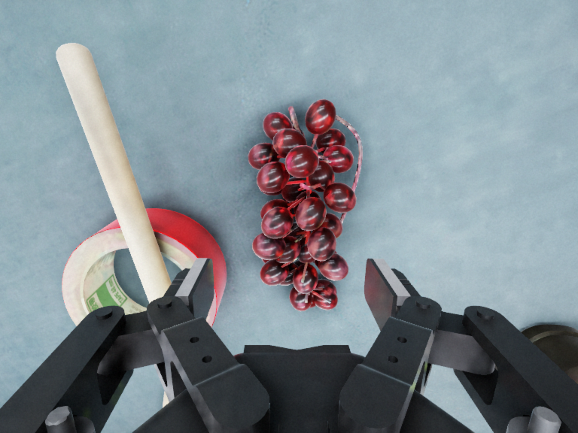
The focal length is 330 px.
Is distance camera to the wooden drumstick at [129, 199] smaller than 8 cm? no
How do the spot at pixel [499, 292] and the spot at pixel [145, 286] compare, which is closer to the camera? spot at pixel [145, 286]
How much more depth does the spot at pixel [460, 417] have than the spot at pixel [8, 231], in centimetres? 6.4
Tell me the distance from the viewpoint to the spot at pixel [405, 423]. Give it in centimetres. 7.3
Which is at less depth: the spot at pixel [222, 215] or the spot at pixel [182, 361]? spot at pixel [182, 361]
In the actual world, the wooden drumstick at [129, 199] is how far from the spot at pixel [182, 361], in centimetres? 12.8
